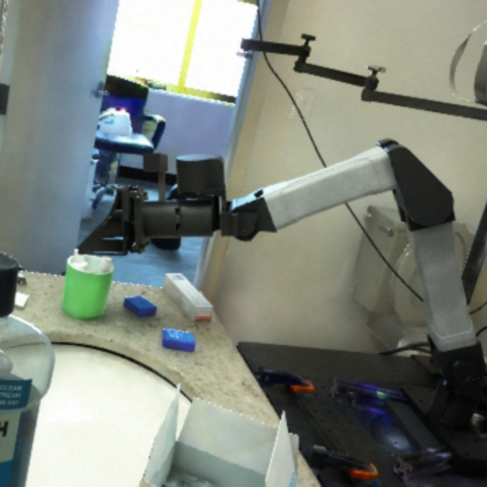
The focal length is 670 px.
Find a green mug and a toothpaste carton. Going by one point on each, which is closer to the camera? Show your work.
Green mug: pixel (81, 305), depth ≈ 105.3 cm
Toothpaste carton: pixel (177, 290), depth ≈ 121.2 cm
Compare the depths: 105.3 < 121.2
Closer to the camera: green mug
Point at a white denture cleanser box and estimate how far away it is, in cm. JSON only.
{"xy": [249, 447], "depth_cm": 52.4}
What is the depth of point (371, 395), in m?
1.120
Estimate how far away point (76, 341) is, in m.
1.030
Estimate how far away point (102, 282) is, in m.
1.047
